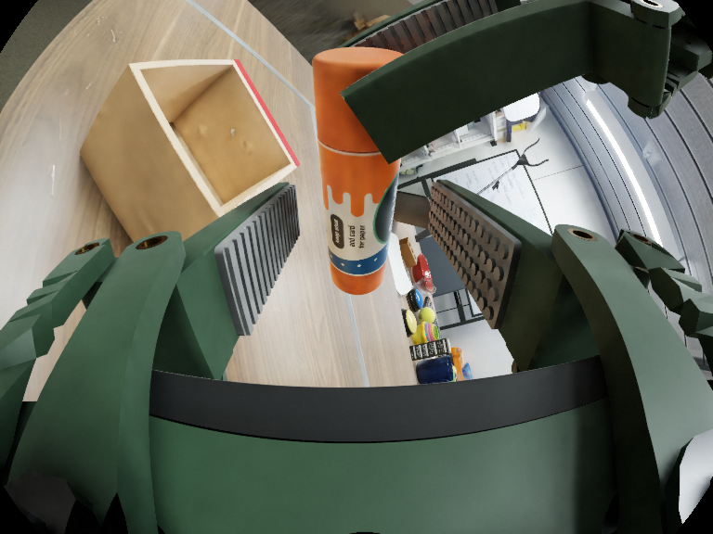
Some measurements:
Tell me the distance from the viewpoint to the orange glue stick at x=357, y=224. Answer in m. Roughly 0.099 m.
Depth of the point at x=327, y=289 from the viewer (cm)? That's 39.9 cm.
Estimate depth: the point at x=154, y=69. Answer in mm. 108 mm.
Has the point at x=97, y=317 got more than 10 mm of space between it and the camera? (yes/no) Yes.
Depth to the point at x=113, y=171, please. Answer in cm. I'd estimate 13.0 cm.
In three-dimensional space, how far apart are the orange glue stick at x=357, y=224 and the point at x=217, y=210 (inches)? It comes to 3.4 in.
